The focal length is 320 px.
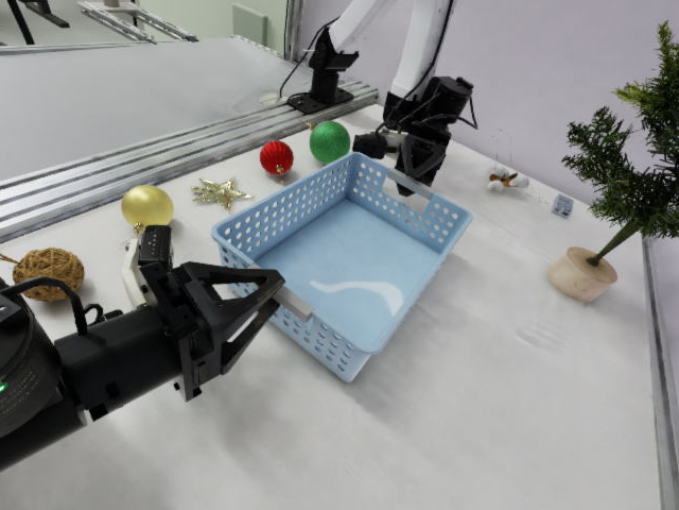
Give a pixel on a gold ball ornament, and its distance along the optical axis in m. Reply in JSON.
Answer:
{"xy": [144, 205], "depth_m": 0.384}

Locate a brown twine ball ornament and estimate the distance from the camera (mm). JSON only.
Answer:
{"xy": [50, 266], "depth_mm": 307}

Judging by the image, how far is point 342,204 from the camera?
54.8cm

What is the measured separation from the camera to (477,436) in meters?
0.326

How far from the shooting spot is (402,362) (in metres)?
0.366

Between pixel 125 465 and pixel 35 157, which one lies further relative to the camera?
pixel 35 157

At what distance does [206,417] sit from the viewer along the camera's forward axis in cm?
28.7

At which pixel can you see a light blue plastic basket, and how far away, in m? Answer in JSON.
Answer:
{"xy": [372, 272], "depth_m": 0.451}

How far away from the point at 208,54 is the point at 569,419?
3.719 feet

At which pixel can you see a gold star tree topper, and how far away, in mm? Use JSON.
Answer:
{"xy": [227, 192], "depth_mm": 500}

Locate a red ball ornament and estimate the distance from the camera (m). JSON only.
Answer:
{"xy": [273, 158], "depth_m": 0.531}

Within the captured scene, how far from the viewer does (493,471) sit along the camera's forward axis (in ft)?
1.006

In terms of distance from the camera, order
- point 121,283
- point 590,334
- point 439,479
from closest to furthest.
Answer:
point 439,479 < point 121,283 < point 590,334

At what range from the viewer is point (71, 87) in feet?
2.093

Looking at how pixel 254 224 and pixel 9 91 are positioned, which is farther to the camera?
pixel 9 91

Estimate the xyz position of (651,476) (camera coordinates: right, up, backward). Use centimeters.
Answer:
(32.1, -22.7, -33.5)

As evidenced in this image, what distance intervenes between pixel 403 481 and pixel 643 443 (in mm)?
288

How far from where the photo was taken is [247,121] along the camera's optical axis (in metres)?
0.659

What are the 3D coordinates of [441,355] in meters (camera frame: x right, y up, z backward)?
(0.121, -0.119, -0.384)

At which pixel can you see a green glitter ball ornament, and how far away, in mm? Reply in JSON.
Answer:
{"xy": [325, 140], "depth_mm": 577}

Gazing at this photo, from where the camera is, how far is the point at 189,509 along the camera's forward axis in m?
0.242

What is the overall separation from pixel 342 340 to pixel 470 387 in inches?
6.97

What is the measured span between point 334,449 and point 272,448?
5.6cm
